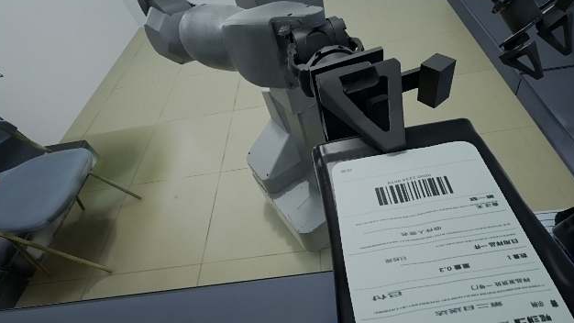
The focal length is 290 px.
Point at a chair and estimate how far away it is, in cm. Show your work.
Pixel: (16, 202)
Opposite edges: (24, 255), (62, 150)
Size in the image = √((62 − 24)² + (255 − 150)²) = 112 px
True size ≈ 51.0 cm
Distance = focal length × true size ÷ size in the image = 290 × 51.0 ÷ 112 = 132.1 cm
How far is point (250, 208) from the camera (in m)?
1.66
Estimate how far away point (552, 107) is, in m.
1.57
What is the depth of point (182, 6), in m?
0.58
